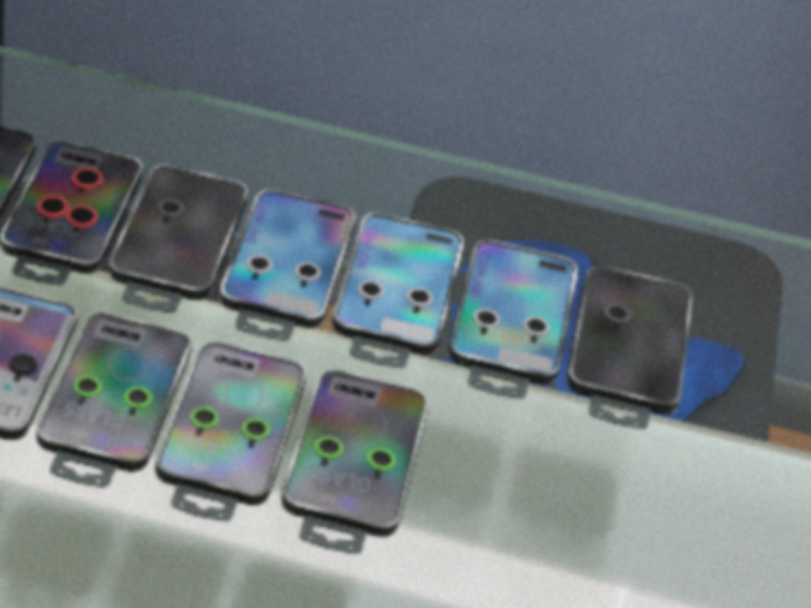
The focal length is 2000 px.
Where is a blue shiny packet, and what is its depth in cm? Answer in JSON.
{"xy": [383, 300], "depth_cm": 102.1}
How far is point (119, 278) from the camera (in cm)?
102.9
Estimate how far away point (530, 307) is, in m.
1.02
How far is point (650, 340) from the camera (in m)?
1.01
